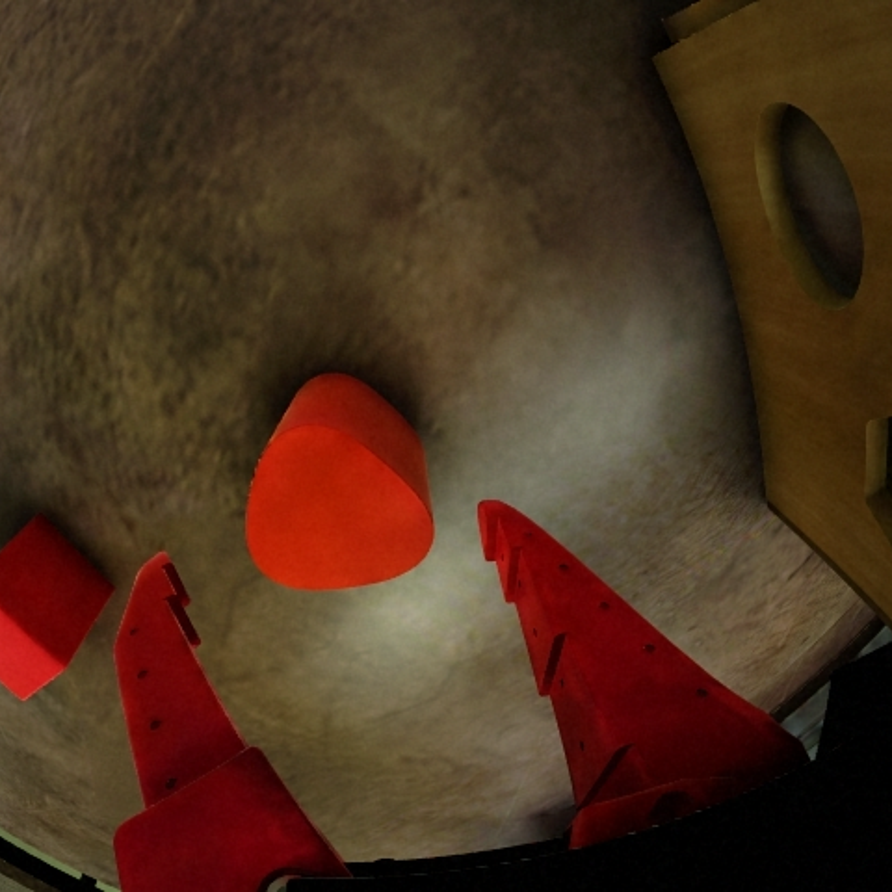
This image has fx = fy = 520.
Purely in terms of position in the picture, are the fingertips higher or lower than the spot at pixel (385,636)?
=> higher
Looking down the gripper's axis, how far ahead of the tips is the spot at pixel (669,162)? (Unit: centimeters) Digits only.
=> 3.6
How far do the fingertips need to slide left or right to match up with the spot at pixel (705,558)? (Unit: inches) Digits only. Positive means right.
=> 4.0
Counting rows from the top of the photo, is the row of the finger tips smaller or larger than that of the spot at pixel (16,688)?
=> smaller
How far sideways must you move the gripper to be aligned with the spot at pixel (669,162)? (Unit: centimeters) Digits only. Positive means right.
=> 7.0
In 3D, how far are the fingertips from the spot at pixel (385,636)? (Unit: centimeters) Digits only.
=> 6.8
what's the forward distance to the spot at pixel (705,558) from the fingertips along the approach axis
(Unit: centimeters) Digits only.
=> 1.7
